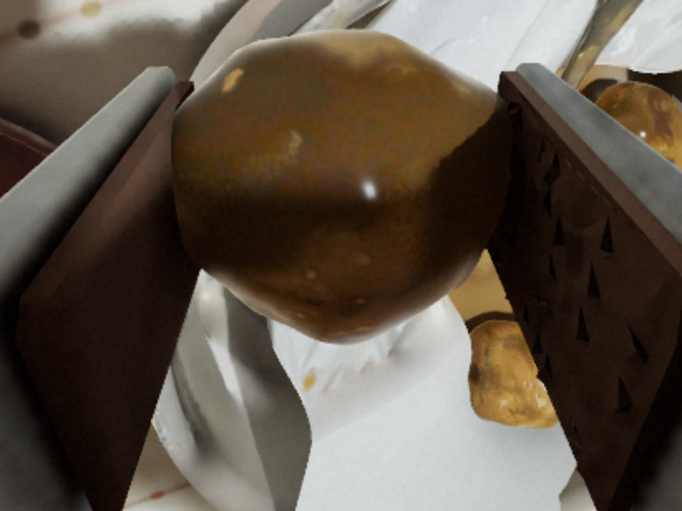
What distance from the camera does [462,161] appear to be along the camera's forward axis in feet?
0.217

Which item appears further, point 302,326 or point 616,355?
point 302,326

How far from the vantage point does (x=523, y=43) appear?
136 mm

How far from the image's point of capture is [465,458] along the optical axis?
237mm

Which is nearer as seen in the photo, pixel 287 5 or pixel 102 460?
pixel 102 460

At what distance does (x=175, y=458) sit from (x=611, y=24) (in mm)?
164

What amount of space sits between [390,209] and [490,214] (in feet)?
0.058

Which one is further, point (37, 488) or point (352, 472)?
point (352, 472)

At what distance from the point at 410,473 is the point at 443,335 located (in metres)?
0.053

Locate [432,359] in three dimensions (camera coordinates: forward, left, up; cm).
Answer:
(19.2, -2.9, -3.3)

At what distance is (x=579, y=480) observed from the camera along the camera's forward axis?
0.237 metres

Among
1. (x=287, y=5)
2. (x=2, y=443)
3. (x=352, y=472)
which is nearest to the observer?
(x=2, y=443)

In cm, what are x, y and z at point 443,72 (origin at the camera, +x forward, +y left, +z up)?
(6.6, -1.2, 2.1)

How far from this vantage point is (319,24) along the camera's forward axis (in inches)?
4.59

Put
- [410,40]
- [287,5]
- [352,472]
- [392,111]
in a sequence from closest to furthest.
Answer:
[392,111] < [410,40] < [287,5] < [352,472]

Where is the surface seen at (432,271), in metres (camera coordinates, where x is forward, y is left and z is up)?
(0.068, -0.011, -0.002)

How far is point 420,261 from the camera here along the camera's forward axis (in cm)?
6.6

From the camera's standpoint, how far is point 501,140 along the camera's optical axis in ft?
0.228

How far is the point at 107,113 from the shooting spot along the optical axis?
6.2cm

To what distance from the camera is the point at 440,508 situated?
0.224 m

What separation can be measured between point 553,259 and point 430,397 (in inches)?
5.98

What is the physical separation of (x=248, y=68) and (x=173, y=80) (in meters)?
0.019
